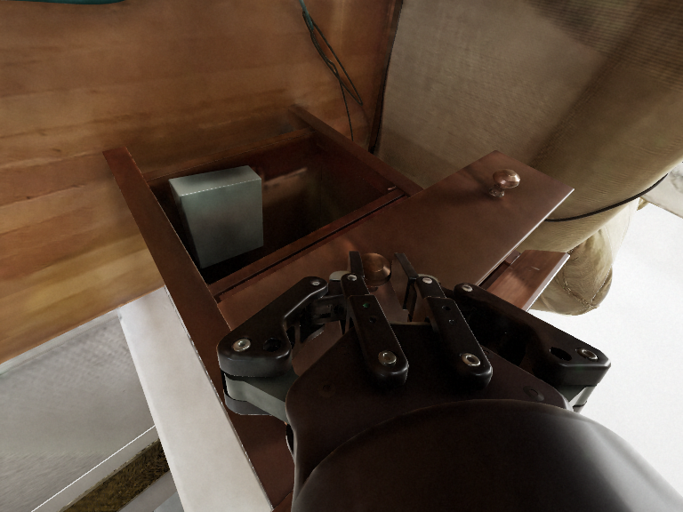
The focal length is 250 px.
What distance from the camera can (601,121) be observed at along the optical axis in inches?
16.97

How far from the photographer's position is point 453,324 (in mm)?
93

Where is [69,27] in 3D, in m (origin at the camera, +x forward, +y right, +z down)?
(0.371, -0.403, -0.340)

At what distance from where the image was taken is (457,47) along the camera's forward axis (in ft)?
1.893

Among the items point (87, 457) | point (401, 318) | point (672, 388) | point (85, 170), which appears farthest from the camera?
point (87, 457)

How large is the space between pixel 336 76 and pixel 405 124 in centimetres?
24.5

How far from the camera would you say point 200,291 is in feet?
1.032

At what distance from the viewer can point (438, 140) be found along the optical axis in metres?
0.719

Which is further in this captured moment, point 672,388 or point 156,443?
point 156,443

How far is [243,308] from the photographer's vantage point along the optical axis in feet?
0.527

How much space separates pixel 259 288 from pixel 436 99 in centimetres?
73.4

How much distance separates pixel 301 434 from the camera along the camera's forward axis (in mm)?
60

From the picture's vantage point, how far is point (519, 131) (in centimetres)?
56.3

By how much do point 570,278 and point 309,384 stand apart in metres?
0.865

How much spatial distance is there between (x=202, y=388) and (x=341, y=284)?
0.684m

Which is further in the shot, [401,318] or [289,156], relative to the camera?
[289,156]

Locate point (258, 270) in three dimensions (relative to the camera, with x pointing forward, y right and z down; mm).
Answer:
(346, -115, 20)
